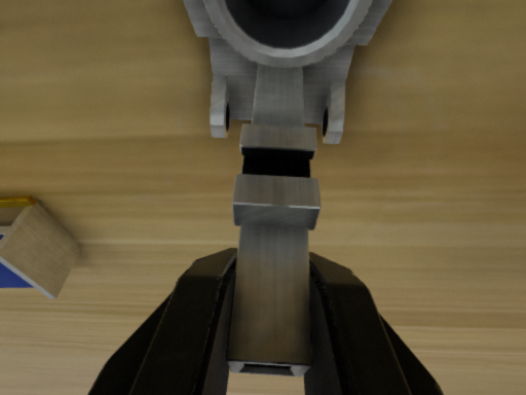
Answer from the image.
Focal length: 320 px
Along the gripper's axis, how far is the bed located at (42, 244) ahead of the jaws?
[A] 9 cm
[B] 2 cm
[C] 1 cm
[D] 5 cm
=> A
From the jaws, how far left or right is the bed?
[A] right: 14 cm
[B] left: 14 cm
=> B
